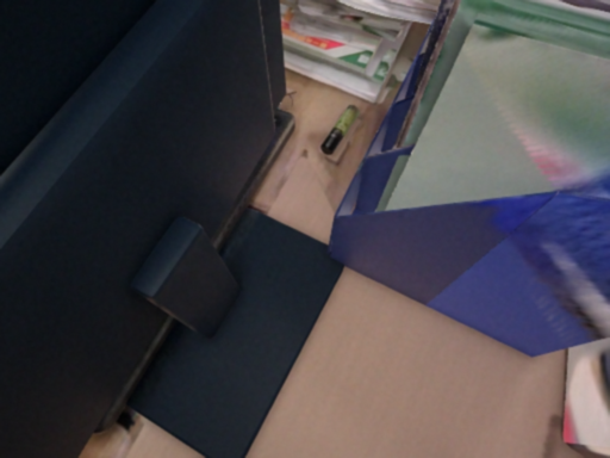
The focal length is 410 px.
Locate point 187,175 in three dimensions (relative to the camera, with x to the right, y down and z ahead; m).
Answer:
(-0.091, -0.041, 0.317)

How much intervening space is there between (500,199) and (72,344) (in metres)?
0.298

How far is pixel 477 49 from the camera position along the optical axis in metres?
0.275

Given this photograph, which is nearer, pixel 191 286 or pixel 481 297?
pixel 191 286

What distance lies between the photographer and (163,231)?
0.317 meters

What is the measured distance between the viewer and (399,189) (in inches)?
16.44

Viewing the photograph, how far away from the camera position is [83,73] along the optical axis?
0.752 ft

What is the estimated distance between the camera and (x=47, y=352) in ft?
0.804

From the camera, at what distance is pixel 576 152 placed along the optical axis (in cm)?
30.1

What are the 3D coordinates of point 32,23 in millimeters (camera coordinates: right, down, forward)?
(-128, -97, 192)

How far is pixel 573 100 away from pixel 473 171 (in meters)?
0.098

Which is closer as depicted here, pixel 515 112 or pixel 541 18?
pixel 541 18

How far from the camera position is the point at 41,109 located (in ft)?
0.700

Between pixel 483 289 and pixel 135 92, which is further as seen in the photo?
pixel 483 289

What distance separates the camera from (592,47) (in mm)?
246

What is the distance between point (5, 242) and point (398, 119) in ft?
1.287

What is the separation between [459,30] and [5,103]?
10.87 inches

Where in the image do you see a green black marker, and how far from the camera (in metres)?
[327,149], 0.557 metres
